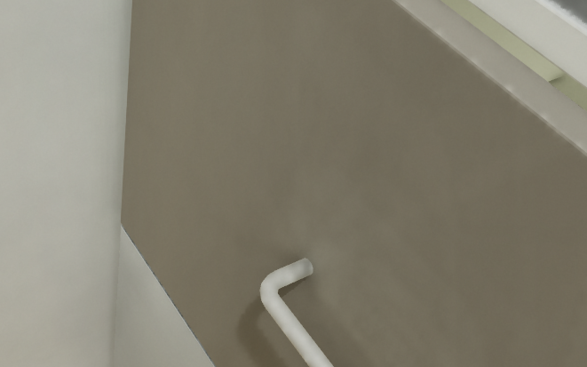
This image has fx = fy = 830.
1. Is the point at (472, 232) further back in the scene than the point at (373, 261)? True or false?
false
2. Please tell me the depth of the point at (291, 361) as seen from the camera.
42.9 cm
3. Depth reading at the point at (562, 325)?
27.0 cm
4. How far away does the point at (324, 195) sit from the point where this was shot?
35.7 cm
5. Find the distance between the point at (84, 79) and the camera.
49.9 cm
